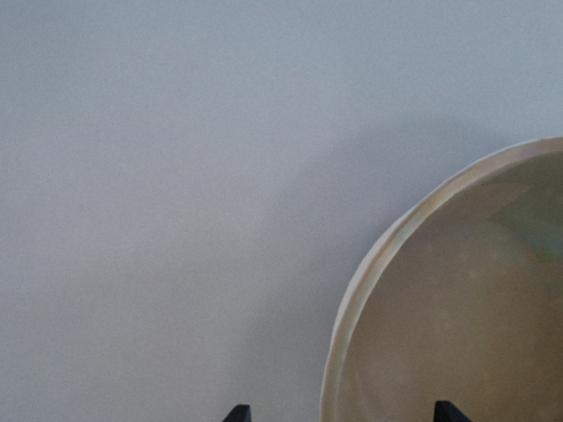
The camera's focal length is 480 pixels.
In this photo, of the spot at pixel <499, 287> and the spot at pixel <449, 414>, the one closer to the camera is the spot at pixel <449, 414>.
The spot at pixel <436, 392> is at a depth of 153 millimetres.
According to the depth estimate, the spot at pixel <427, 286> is 147 millimetres from the camera.
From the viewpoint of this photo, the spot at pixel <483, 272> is 151 millimetres away.
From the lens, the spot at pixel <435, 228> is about 144 millimetres away.
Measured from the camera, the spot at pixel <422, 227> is 139 millimetres away.
